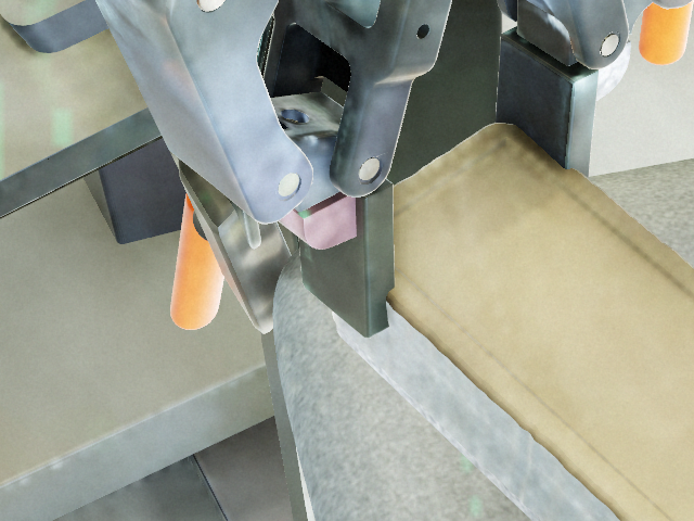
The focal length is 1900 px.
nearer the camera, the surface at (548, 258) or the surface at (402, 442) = The surface at (548, 258).
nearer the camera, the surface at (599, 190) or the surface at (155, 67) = The surface at (155, 67).
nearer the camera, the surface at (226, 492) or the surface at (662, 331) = The surface at (662, 331).
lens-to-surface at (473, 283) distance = 370 millimetres.
